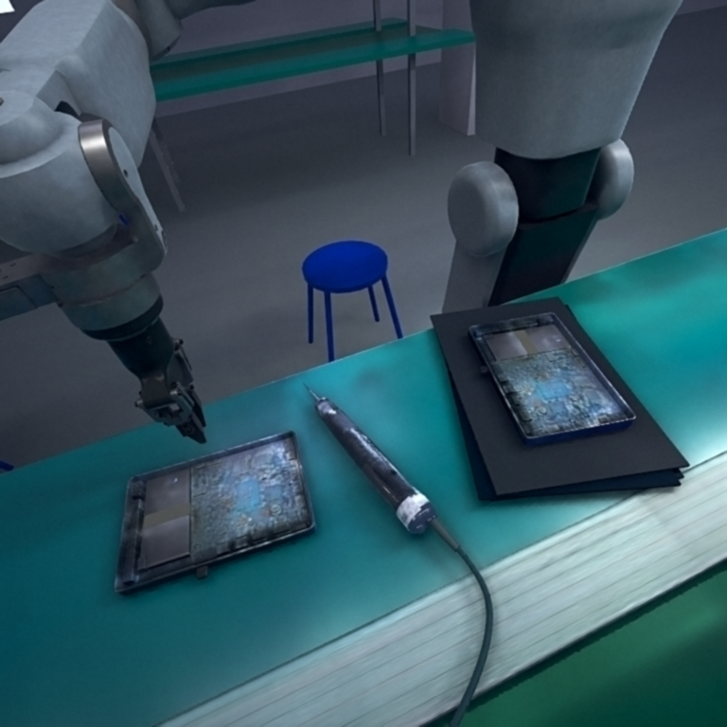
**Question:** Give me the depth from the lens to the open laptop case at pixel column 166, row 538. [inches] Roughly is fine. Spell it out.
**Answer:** eighteen inches

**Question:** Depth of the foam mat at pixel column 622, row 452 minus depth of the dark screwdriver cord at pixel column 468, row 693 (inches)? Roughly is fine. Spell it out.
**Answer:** six inches

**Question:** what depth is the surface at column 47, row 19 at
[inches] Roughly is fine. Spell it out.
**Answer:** thirteen inches

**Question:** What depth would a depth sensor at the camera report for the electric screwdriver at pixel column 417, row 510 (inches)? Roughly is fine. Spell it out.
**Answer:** seventeen inches

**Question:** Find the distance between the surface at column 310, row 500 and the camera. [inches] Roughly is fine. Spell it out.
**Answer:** nineteen inches

